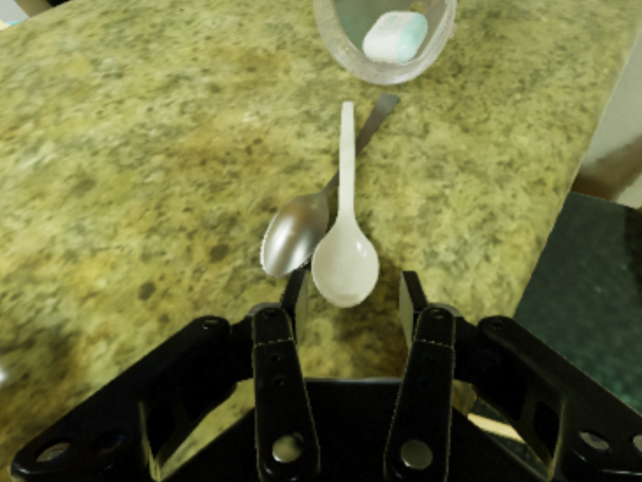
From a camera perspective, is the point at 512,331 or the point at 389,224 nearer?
the point at 512,331

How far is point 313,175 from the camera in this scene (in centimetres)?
23.2

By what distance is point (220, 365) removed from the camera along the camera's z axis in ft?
0.384

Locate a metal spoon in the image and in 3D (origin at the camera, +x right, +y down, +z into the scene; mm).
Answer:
[299, 224], at (-10, -9, 195)

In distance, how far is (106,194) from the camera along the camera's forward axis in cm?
23.6

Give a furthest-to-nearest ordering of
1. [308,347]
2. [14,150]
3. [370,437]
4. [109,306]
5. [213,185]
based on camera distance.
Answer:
[14,150]
[213,185]
[109,306]
[308,347]
[370,437]

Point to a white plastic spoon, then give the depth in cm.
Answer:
(347, 255), 19.6 cm

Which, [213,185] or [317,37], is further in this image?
[317,37]

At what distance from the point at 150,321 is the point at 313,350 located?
0.285 feet

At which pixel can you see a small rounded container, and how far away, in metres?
(405,36), 0.257 metres

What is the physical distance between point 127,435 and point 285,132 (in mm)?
215

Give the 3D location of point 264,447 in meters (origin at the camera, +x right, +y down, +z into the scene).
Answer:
(-0.010, 0.040, 0.068)

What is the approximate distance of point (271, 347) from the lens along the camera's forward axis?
0.097 meters

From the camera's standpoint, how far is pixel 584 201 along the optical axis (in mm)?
597

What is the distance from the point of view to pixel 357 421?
0.261 feet

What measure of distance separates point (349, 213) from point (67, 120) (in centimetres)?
23.0

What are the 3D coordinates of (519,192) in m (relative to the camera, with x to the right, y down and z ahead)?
(0.132, -0.032, 0.212)

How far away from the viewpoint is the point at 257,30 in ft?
1.080

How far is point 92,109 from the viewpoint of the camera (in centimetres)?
28.1

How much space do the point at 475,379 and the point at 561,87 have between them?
0.276 metres
